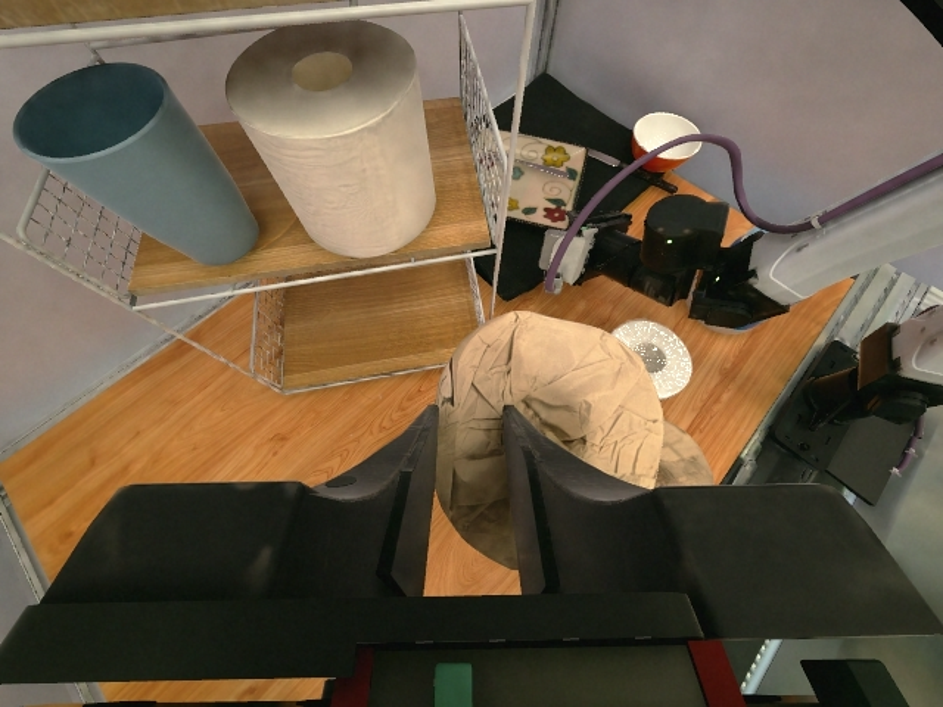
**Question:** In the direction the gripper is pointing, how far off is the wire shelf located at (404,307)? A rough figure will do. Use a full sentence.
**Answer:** In the pointing direction, the distance still to close between the jaws and the wire shelf located at (404,307) is 0.33m.

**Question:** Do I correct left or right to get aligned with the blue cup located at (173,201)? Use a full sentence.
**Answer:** To grasp the blue cup located at (173,201), the jaws have to slide left.

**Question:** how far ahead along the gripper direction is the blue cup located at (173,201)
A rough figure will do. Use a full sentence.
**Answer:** Along the tool axis, the blue cup located at (173,201) sits beyond the tool tip by 0.12m.

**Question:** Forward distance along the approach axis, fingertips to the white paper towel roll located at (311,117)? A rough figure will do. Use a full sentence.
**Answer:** Counting only the direction the gripper points, the white paper towel roll located at (311,117) is ahead of the jaw tips by 0.14m.

